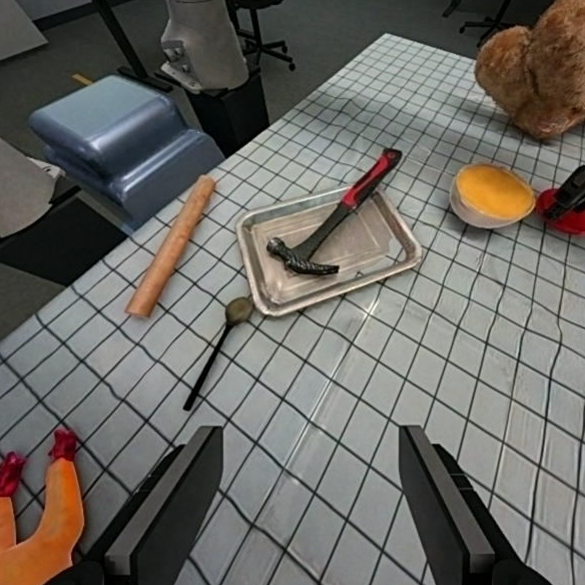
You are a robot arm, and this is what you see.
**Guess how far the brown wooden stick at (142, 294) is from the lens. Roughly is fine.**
about 32 cm

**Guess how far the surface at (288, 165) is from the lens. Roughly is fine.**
about 40 cm

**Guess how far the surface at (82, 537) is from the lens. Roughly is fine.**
about 27 cm

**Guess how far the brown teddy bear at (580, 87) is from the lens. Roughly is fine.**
about 26 cm

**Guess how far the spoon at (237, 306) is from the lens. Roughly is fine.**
about 31 cm

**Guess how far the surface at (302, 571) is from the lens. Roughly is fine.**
about 24 cm

